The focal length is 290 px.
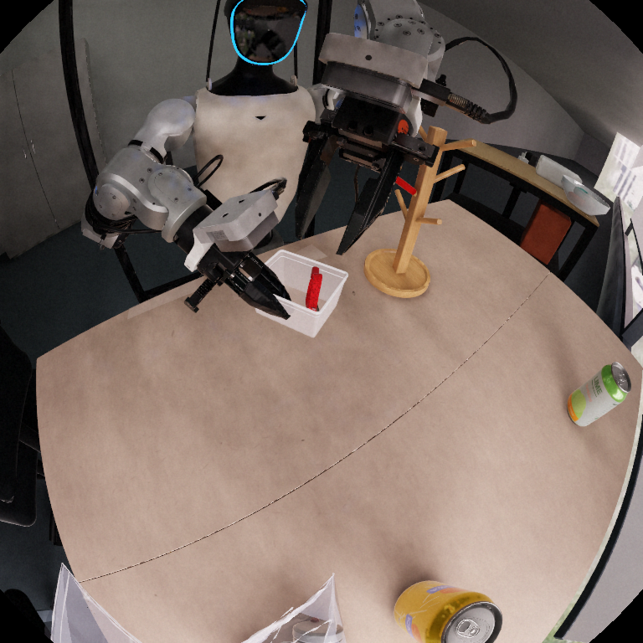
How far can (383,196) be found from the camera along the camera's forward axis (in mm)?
167

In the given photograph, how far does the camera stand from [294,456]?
30.1 centimetres

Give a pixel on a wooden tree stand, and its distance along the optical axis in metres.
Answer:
[380, 266], 0.515 metres

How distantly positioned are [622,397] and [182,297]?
2.350ft

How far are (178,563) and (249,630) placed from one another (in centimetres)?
10.5

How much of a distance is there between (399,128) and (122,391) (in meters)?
0.430

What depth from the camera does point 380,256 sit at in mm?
536

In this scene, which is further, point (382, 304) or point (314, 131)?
point (382, 304)

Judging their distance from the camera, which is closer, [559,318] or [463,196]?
[559,318]

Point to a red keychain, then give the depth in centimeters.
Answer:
(315,292), 28.5 centimeters

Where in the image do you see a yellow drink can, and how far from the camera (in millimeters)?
(424, 607), 143 millimeters

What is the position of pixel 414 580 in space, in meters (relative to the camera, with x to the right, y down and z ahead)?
(0.099, 0.277, 0.209)

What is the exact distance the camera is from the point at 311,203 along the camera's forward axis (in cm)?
17.2

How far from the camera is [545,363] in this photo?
406 millimetres

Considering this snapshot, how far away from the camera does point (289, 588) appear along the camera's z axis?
0.662ft

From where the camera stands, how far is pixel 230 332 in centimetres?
40.7

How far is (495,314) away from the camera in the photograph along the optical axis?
1.554 feet

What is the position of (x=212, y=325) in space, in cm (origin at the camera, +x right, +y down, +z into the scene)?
(-16.5, 0.6, 41.3)

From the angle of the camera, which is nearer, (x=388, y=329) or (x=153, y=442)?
(x=153, y=442)

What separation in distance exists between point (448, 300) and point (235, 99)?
490 millimetres
